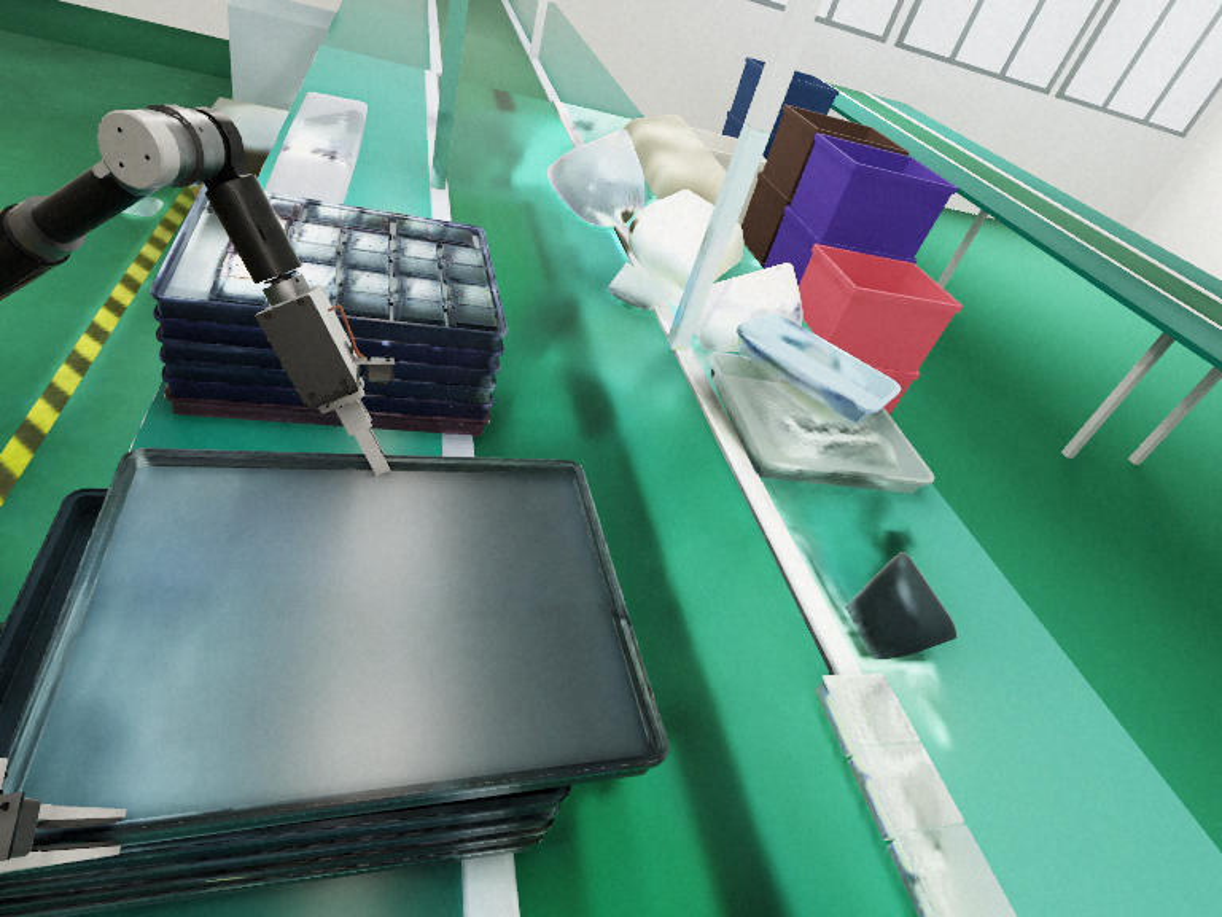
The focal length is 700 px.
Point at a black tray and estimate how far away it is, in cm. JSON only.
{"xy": [317, 569], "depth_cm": 57.3}
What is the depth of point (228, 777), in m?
0.44
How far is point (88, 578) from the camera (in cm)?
50.5
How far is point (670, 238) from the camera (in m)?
1.67
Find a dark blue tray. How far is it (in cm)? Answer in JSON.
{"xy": [191, 354], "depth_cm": 84.6}
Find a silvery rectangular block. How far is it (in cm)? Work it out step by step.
Pixel: (406, 253)
Opposite edges: (393, 257), (440, 259)
Size in pixels = √((440 - 393)² + (259 - 257)²) = 47 px
Actual size ≈ 6.7 cm
Depth = focal length · actual size / size in pixels = 700 · 6.7 / 47 = 99.8 cm
